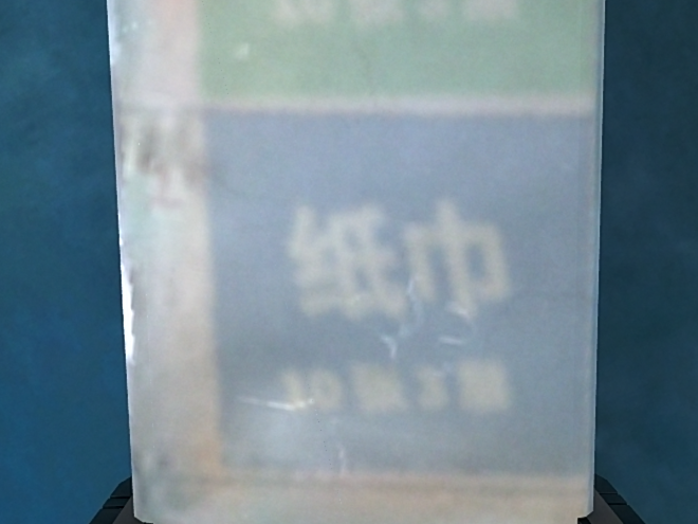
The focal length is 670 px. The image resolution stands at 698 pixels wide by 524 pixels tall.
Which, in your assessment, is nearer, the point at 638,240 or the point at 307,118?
the point at 307,118

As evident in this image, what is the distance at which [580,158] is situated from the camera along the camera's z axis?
0.337 feet

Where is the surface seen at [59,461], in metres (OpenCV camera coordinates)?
(-0.091, 0.063, 0.212)

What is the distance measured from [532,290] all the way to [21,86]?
17.0 centimetres

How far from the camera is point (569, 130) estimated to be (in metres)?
0.10

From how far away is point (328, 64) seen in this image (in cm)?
10.0

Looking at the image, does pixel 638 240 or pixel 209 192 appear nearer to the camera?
pixel 209 192

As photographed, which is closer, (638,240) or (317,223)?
(317,223)

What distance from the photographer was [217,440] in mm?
107

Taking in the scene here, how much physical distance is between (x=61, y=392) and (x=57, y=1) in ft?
0.39

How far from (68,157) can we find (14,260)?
3.6 centimetres

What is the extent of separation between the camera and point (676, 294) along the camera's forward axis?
206 millimetres

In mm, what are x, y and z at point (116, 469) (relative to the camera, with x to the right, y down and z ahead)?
(-73, 65, 212)

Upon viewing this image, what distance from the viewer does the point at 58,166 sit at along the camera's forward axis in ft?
0.67

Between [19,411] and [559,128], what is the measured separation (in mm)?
186

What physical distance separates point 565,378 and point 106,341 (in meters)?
0.15

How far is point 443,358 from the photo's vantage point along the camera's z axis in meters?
0.11

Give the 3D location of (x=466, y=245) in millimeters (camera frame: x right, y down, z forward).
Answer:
(18, -3, 104)

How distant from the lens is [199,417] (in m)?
0.11

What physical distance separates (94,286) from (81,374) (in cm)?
2.8

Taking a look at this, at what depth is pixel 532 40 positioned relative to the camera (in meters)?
0.10
